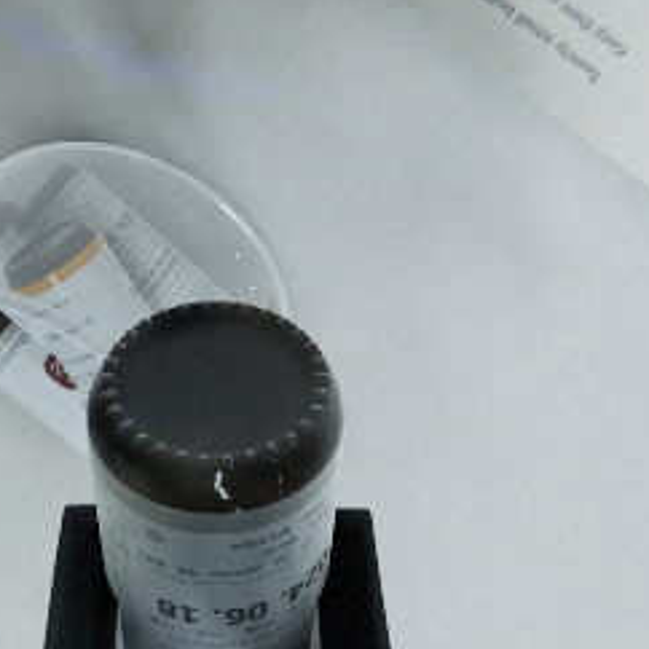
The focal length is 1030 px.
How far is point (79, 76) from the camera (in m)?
0.250
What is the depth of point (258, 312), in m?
0.099
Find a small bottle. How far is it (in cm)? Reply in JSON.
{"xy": [253, 513], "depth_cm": 8.8}
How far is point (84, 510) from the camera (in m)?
0.114
